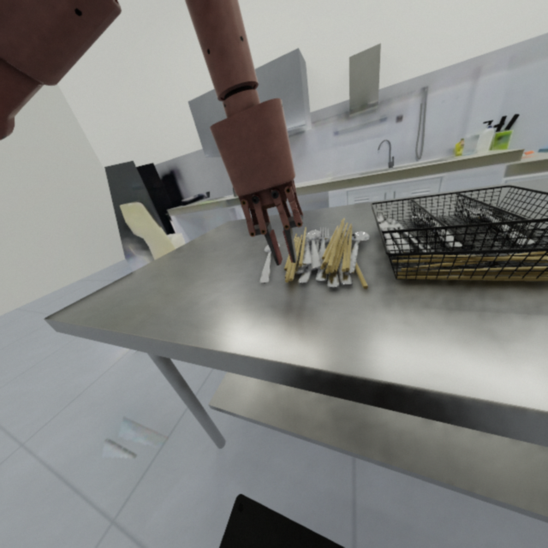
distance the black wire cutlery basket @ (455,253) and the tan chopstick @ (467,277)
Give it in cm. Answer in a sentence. The actual distance between the black wire cutlery basket @ (455,253) and the tan chopstick @ (467,277) is close to 5.2cm.
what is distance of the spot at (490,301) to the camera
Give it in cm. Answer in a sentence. From the viewpoint of this photo, the spot at (490,301) is 21.1cm away.
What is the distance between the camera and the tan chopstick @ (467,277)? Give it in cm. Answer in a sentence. The range from the camera to the tan chopstick @ (467,277) is 23.9cm.
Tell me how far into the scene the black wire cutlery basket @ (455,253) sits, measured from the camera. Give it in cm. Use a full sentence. The distance between the camera and the black wire cutlery basket @ (455,253) comes out to 21.6cm.
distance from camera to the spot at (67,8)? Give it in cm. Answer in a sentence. The distance between the lens and the spot at (67,8) is 13.7cm.
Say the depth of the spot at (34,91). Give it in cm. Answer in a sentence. The photo places the spot at (34,91) at a depth of 17.3cm.
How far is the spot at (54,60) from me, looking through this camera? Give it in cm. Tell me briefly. The camera is separated from the spot at (54,60) by 15.6cm.
